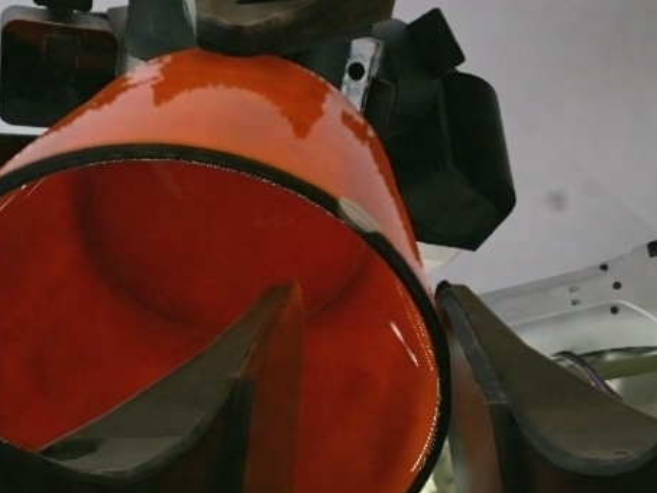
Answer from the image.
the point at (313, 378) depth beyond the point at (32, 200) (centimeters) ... 3
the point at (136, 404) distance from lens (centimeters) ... 9
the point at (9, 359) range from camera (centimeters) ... 16
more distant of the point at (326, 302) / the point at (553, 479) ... point at (326, 302)
